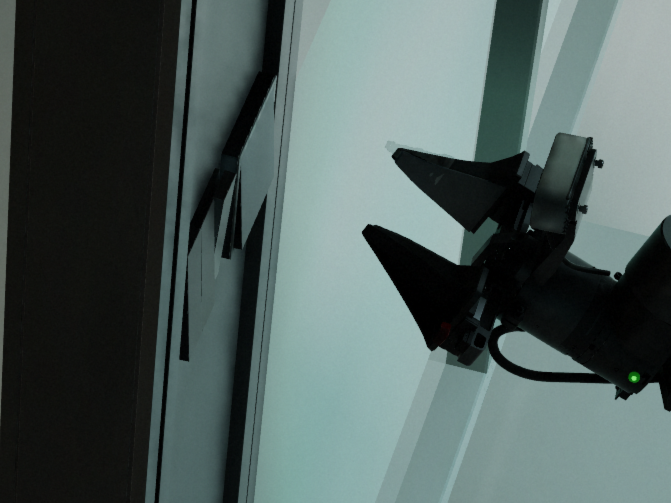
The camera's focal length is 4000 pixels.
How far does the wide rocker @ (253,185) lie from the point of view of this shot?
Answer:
approx. 2.51 meters
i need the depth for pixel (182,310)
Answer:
approx. 2.39 meters
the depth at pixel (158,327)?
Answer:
approx. 2.34 meters
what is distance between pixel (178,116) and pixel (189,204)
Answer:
approx. 0.10 meters
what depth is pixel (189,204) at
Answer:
approx. 2.33 meters
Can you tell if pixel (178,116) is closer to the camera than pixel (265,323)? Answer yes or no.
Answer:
yes
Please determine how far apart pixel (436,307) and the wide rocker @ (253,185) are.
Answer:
approx. 0.14 meters
